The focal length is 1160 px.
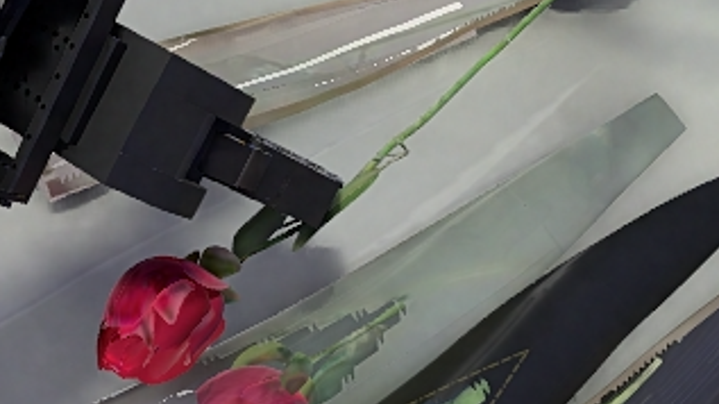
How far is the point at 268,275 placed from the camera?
689 mm

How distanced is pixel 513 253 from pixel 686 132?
162 millimetres

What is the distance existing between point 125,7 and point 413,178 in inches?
9.36

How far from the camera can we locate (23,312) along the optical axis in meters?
0.671

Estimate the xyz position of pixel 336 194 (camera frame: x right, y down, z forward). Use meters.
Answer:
(-0.011, -0.004, 0.571)

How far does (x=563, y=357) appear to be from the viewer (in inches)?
25.25

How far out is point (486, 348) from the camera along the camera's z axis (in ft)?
2.092

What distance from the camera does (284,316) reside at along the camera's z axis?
636 millimetres

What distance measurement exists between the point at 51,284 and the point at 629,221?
0.351m

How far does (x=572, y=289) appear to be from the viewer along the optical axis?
0.670 m

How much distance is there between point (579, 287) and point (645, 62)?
202mm

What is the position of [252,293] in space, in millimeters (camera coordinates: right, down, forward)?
(-62, 54, 682)

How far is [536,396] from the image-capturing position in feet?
2.044

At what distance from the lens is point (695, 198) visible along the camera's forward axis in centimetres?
71.8

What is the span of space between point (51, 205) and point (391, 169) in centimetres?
20.9

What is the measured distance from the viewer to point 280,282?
687mm

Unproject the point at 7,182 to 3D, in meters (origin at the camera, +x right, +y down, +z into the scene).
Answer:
(-0.126, -0.007, 0.424)
